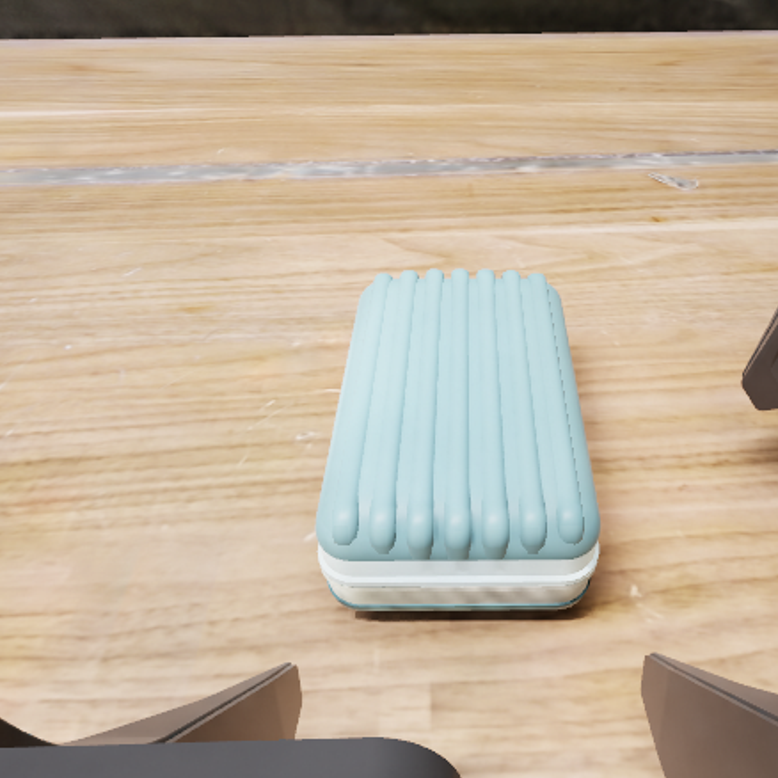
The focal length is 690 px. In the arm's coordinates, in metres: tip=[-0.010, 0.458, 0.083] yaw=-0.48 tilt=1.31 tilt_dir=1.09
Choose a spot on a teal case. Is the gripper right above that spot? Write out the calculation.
Teal case: pixel (427, 395)
Going straight down, the gripper lands at: (471, 747)
Error right in the image ≈ -0.012 m
Error up in the image ≈ 0.077 m
Image right, in the arm's axes = (cos(yaw), sin(yaw)) = (cos(-0.48), sin(-0.48)) = (0.887, -0.462)
Image up, in the arm's axes = (-sin(yaw), cos(yaw)) = (0.462, 0.887)
Move = error right * image right + error up * image up = -0.012 * (0.887, -0.462) + 0.077 * (0.462, 0.887) = (0.025, 0.074) m
Goal = tip + move = (-0.010, 0.458) + (0.025, 0.074) = (0.015, 0.532) m
Length of the move = sqrt(0.025^2 + 0.074^2) = 0.078 m
Lined up (within 0.02 m)? 0.078 >= 0.02, so no
